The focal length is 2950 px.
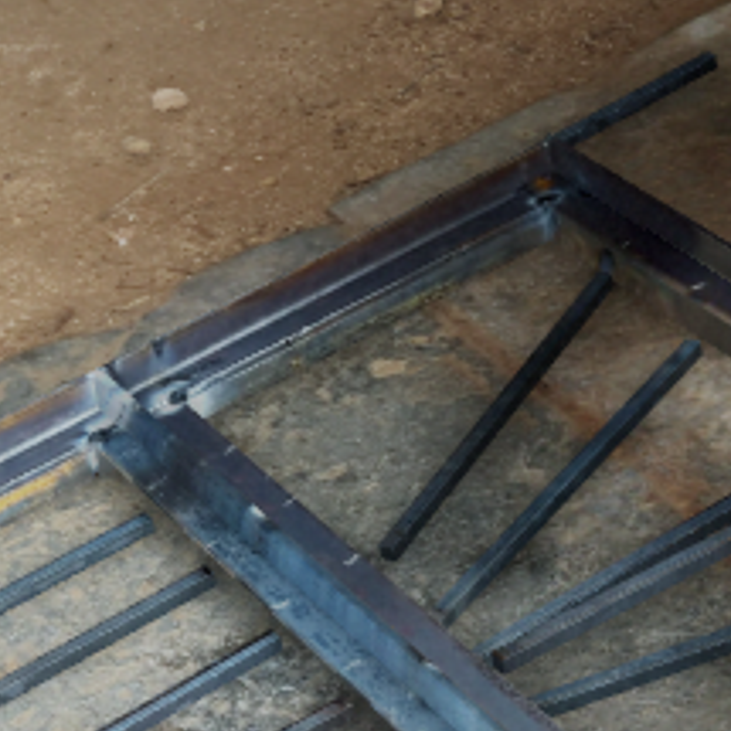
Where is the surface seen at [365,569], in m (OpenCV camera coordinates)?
(0.000, 0.119, 1.721)

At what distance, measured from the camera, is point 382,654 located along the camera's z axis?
1646mm

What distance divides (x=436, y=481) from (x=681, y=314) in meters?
0.21

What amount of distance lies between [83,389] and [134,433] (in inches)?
2.13

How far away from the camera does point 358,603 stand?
166.0cm

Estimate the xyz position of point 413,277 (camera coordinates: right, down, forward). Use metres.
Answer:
(0.032, -0.059, 1.970)

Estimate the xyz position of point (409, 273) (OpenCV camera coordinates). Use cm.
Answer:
(3.0, -6.1, 196.9)

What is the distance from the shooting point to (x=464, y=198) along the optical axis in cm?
200.4

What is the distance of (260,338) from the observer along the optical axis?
6.379ft

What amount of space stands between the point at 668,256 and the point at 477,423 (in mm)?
183

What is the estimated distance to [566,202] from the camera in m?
2.00

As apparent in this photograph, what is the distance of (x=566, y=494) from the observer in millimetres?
1780

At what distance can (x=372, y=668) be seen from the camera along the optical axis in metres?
1.65

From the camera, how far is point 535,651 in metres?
1.63

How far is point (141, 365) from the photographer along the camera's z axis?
1919mm
